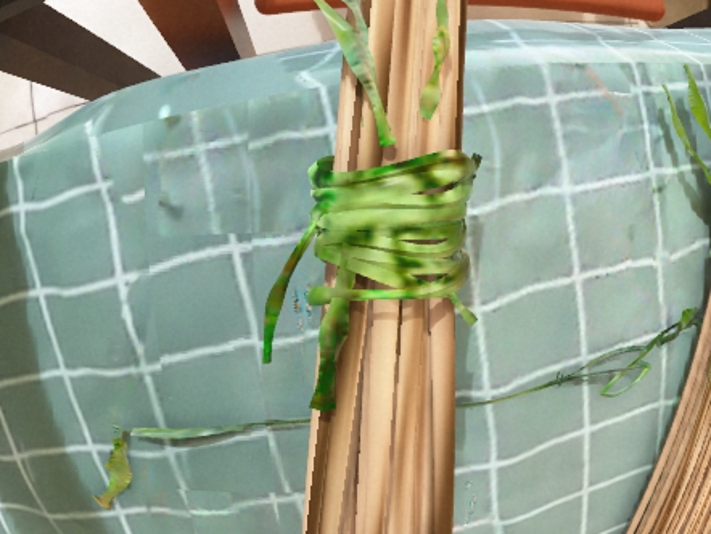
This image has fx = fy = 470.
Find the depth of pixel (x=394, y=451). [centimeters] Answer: 10.6 centimeters
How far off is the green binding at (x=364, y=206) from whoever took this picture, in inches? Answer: 3.5 inches
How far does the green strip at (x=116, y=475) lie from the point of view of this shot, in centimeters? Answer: 19.3 centimeters
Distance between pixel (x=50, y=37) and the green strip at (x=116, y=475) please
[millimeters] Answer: 294 millimeters
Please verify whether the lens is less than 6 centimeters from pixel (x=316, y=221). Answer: No
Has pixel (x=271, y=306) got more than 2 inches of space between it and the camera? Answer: Yes
